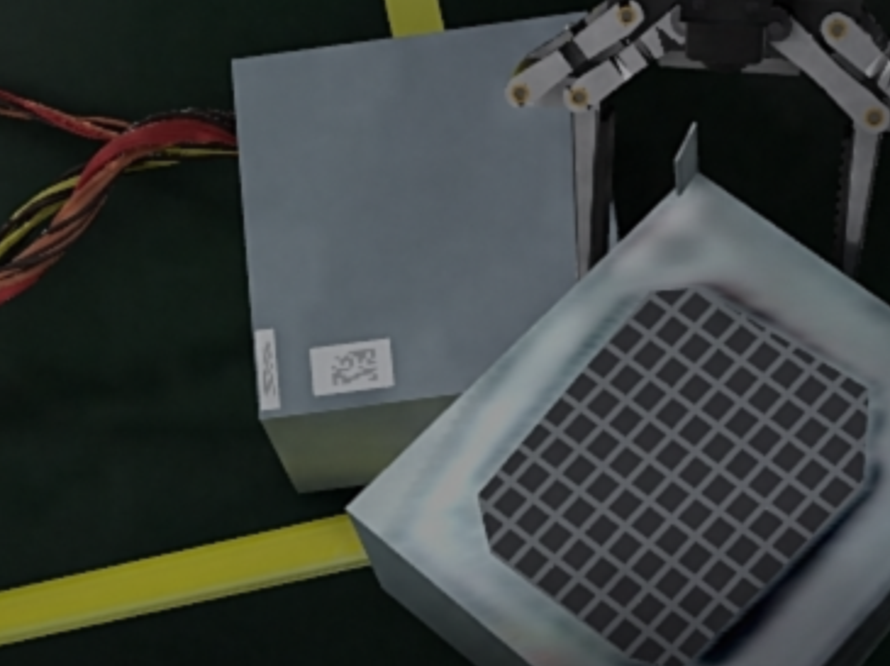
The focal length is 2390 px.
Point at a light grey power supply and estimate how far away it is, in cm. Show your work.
Position in the image: (532, 533)
Endpoints: (527, 332), (875, 648)
Size in the image = sqrt((875 - 527)**2 + (648 - 332)**2) = 470 px
True size ~ 15.0 cm
Distance = focal length * true size / size in the image = 2390 * 15.0 / 470 = 76.3 cm
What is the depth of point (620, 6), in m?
0.766
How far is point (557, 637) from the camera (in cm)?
73.8
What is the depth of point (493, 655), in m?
0.774
